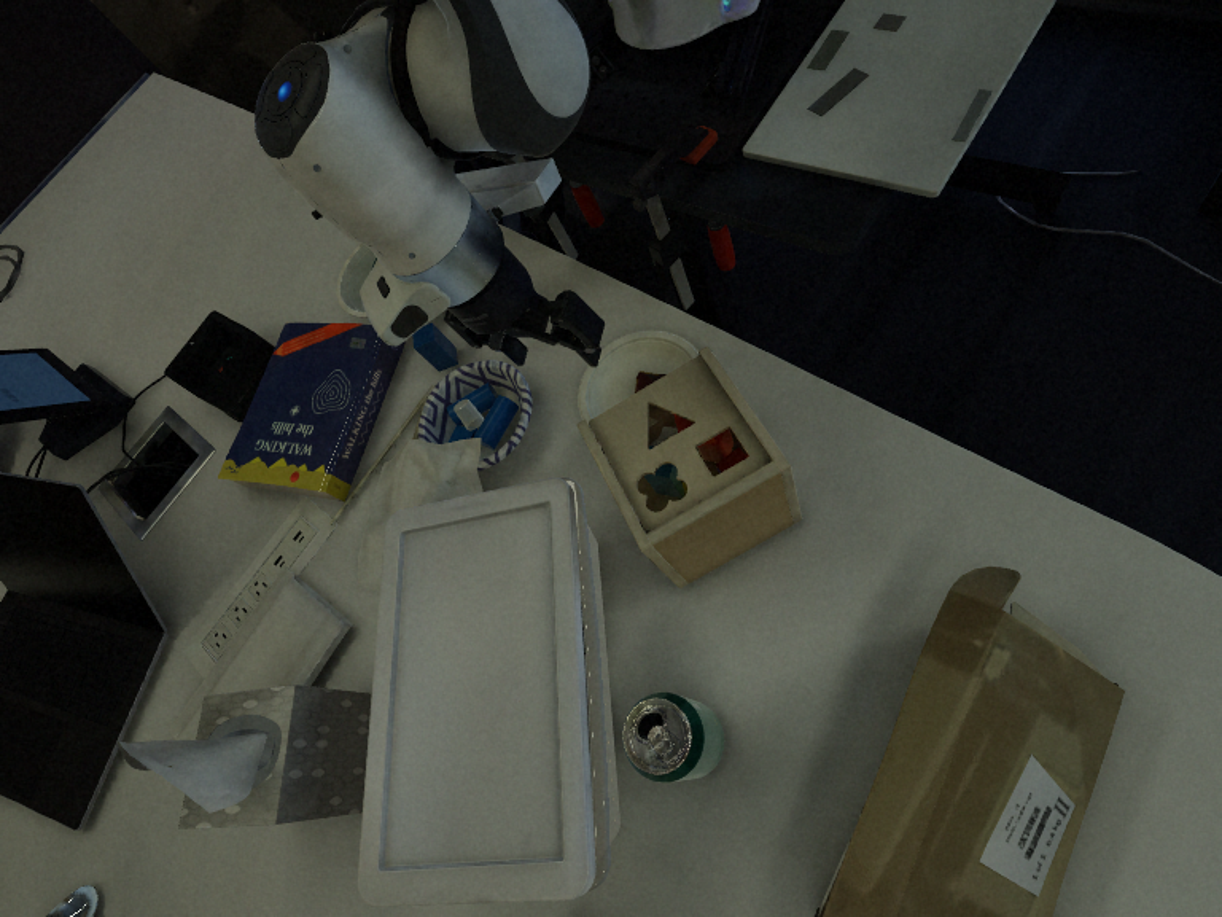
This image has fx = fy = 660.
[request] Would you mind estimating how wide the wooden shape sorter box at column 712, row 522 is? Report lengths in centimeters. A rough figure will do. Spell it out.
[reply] Fourteen centimetres
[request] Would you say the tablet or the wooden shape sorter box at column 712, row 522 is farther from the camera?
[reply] The tablet
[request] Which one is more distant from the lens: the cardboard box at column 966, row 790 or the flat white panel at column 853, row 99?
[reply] The flat white panel
